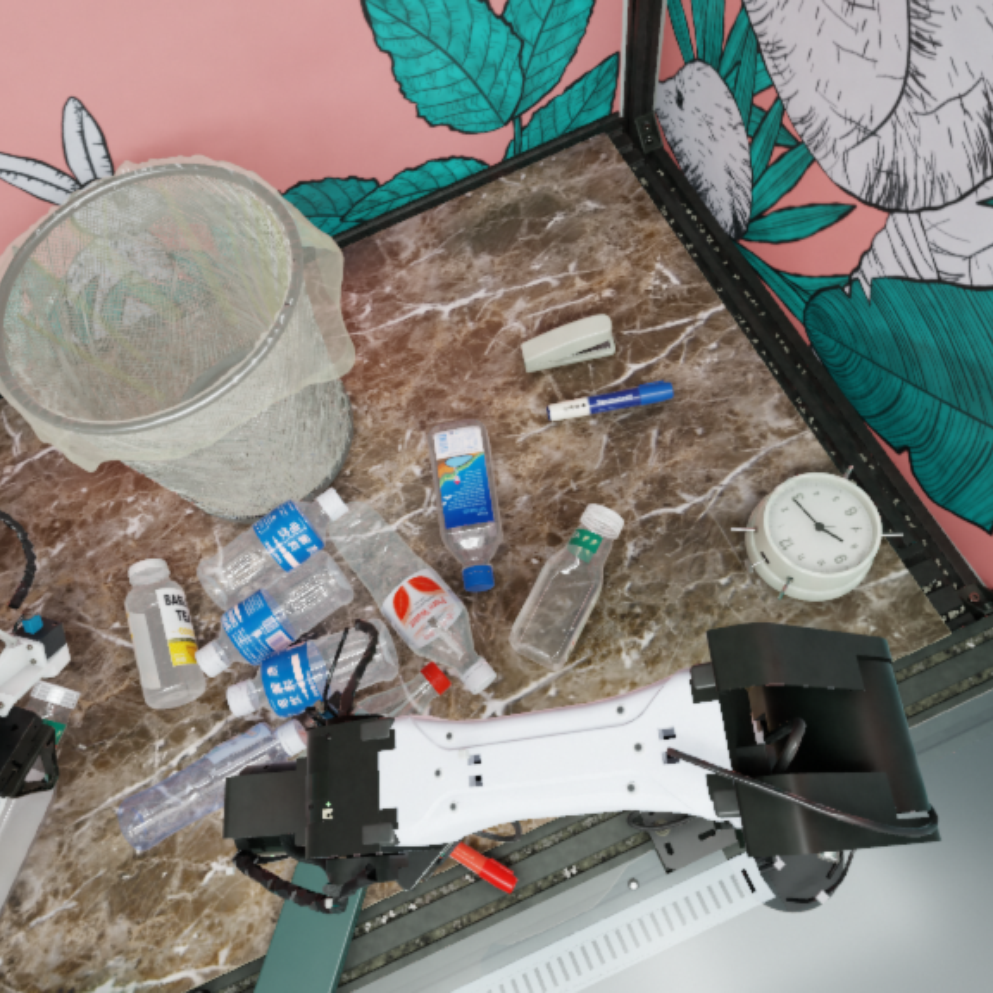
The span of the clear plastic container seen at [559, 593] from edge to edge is 0.060 metres.
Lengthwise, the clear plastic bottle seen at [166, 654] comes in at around 0.144 metres.
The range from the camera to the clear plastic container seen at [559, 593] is 0.775 metres.
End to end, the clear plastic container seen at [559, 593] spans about 0.151 metres.
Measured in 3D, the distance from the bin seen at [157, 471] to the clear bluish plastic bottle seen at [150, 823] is 0.322 metres.
